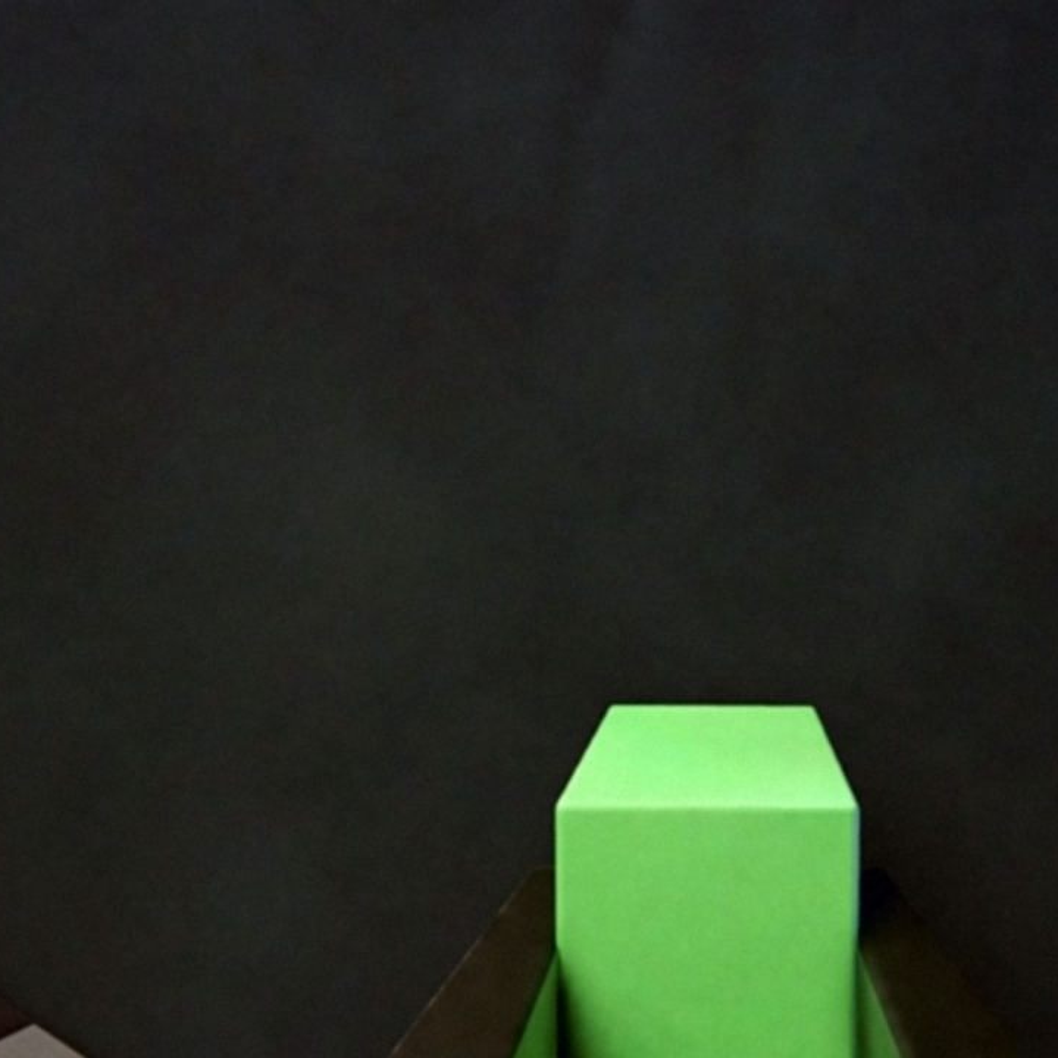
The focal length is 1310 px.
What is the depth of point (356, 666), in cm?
22.0
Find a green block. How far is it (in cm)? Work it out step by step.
Pixel: (723, 817)
Opposite edges: (557, 901), (857, 903)
Span in pixels = √((857 − 557)² + (903 − 901)²) = 300 px
Actual span ≈ 2.8 cm
Depth = focal length × actual span ÷ span in pixels = 1310 × 2.8 ÷ 300 = 12.2 cm
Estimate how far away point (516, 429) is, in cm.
21.8
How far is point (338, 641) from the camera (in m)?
0.22
